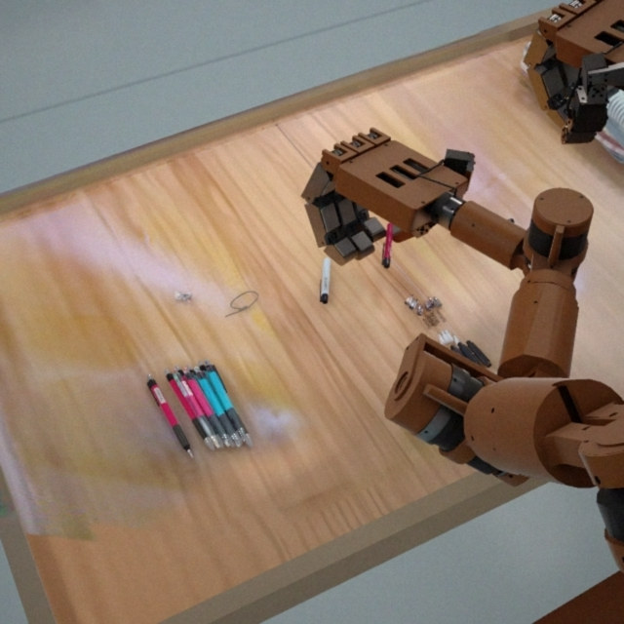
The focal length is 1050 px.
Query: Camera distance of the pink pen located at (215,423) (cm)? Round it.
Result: 129
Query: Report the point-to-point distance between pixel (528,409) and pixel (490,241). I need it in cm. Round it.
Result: 49
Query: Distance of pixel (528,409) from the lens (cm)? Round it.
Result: 79
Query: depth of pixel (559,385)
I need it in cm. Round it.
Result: 80
